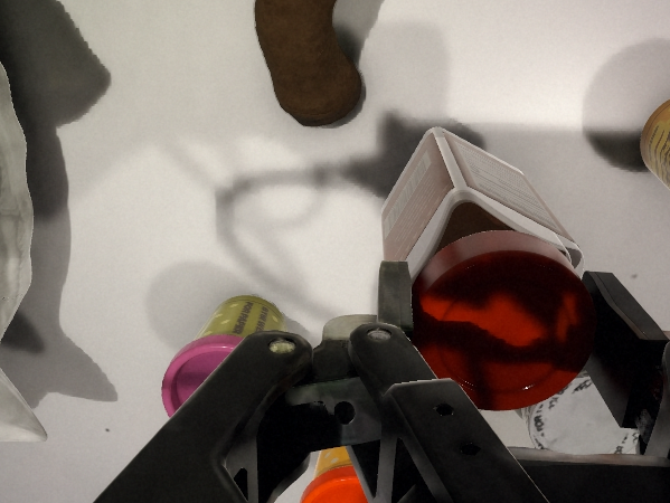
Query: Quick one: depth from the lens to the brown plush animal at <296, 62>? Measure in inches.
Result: 8.3 inches
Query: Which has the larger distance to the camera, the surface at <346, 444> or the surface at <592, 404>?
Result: the surface at <592, 404>
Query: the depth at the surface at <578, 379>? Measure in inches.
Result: 8.4 inches
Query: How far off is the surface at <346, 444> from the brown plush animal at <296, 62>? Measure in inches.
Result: 5.2 inches
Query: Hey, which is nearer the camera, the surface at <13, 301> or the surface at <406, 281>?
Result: the surface at <406, 281>
